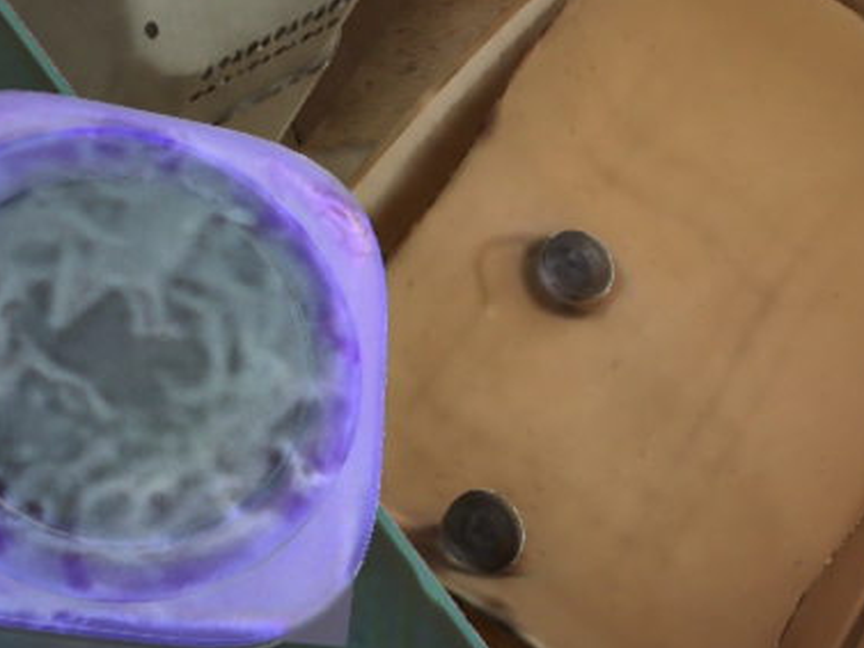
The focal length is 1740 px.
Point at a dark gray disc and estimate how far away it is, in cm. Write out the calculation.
Pixel: (585, 266)
Edge pixels: (547, 241), (601, 295)
Span in pixels = √((601 - 547)² + (295 - 241)²) = 76 px
Real span ≈ 4.4 cm
Depth = focal length · real span / span in pixels = 1740 · 4.4 / 76 = 100.7 cm
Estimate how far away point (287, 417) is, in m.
0.453
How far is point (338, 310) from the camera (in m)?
0.475
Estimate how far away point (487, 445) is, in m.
1.031
